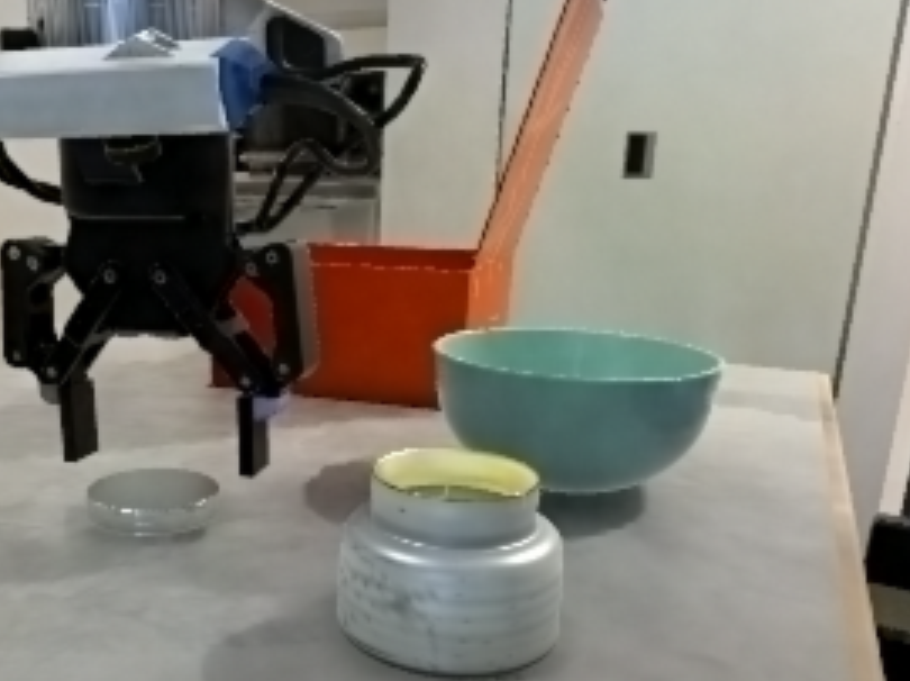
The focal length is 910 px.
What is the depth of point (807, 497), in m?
0.487
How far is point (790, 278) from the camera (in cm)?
200.3
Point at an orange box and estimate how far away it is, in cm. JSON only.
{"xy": [382, 305], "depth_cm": 64.5}
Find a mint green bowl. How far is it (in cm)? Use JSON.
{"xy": [584, 416], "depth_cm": 42.5}
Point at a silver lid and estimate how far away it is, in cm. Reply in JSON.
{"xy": [143, 490], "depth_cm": 43.5}
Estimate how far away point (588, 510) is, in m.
0.460
